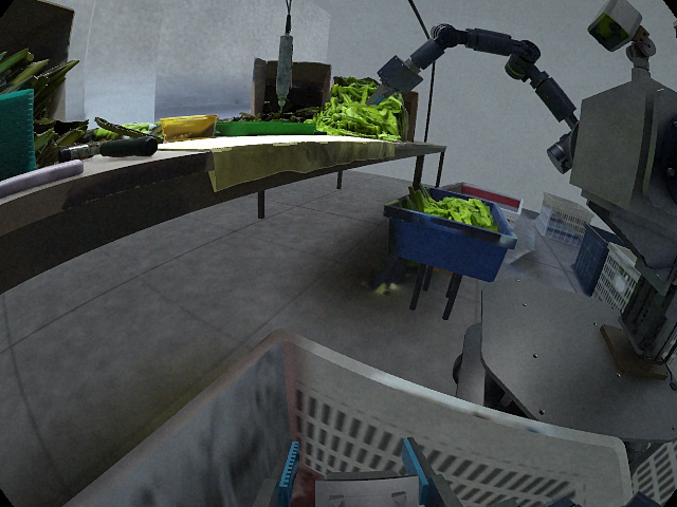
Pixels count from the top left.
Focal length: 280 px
the depth at the spot at pixel (x=167, y=149) (cm)? Roughly is fine.
Answer: 28cm
Which one is deeper in the image, the pale pink slab at (x=47, y=172) or the blue crate at (x=408, y=232)?
Answer: the blue crate
Camera-wise, the spot at pixel (x=434, y=417) or the spot at pixel (x=442, y=318), which is closer?
Answer: the spot at pixel (x=434, y=417)
Camera-to-yellow towel at (x=275, y=154) range (cm)? Roughly is fine.
Answer: 34cm
How far from the camera would you say the spot at pixel (x=559, y=445) is (cm)? Roughly is fine.
Answer: 25cm
The spot at pixel (x=172, y=502) is how far from the camera (cm)? Roughly is fine.
Answer: 23cm
camera to the spot at pixel (x=212, y=184) distance pls
Report lengths in cm. Roughly is fine.
Answer: 27cm
